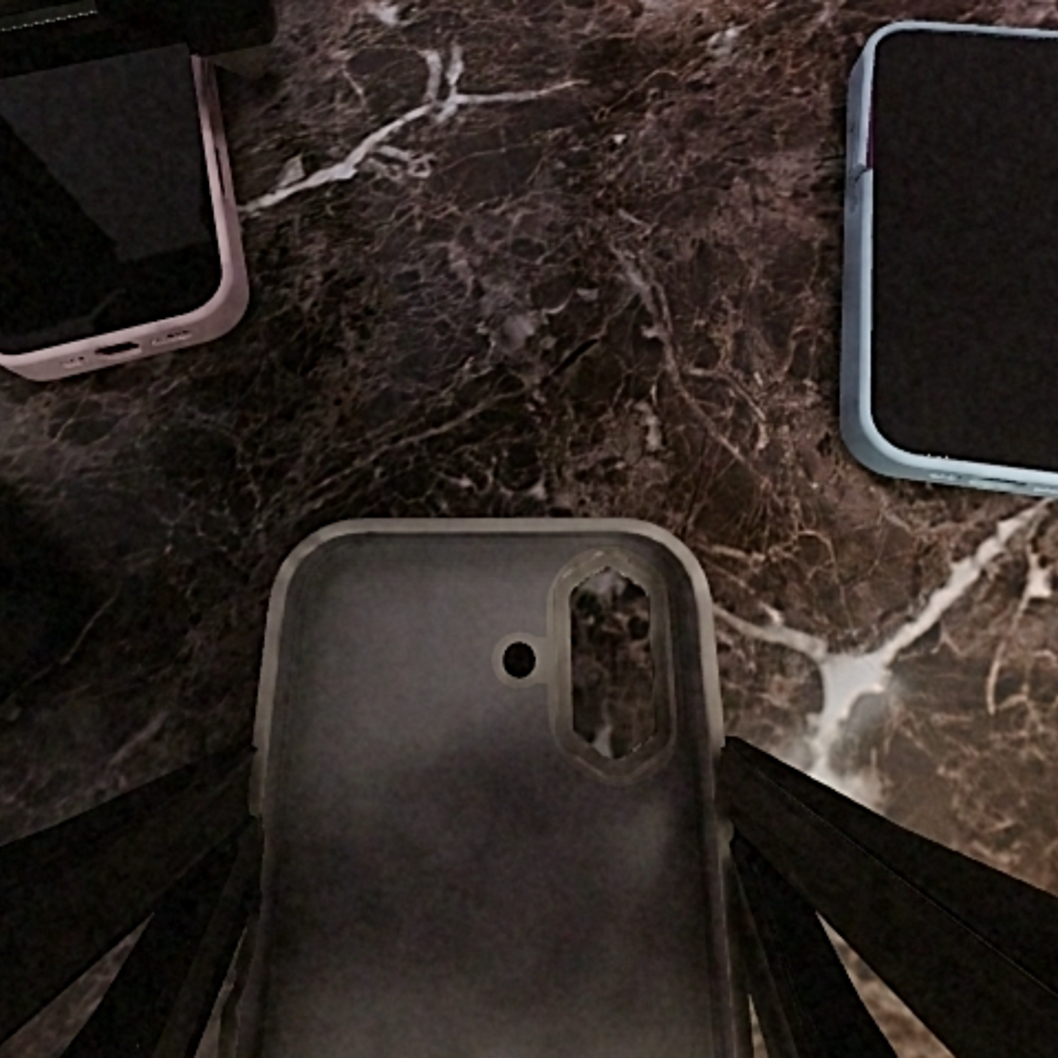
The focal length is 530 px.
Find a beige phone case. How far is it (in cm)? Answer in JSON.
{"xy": [609, 915], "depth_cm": 8.6}
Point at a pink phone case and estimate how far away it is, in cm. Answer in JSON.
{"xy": [188, 325], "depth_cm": 14.9}
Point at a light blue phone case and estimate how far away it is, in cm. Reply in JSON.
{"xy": [900, 466], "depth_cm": 13.8}
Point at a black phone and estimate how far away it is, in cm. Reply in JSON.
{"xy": [959, 225], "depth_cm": 15.2}
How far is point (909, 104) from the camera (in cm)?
16.2
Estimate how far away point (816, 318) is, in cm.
15.9
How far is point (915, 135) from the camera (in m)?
0.16
